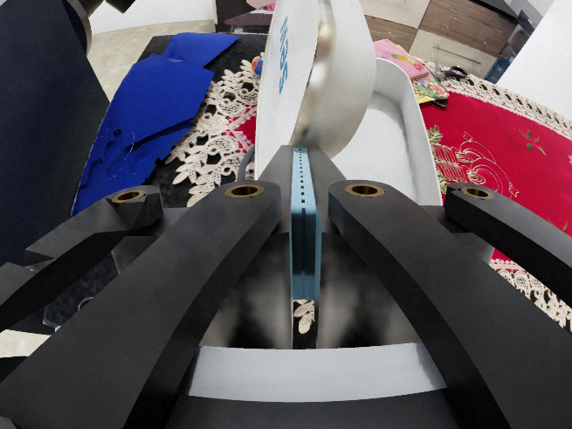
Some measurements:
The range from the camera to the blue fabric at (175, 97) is 28.3 cm.
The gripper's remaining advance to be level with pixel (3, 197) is 5.0 cm.
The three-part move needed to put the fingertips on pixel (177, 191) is 10.8 cm to the left, 5.2 cm down and 13.5 cm forward.
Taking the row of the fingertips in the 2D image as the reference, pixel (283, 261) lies below it.
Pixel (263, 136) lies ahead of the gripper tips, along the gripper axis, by 10.8 cm.
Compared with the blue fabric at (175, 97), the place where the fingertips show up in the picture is lower.
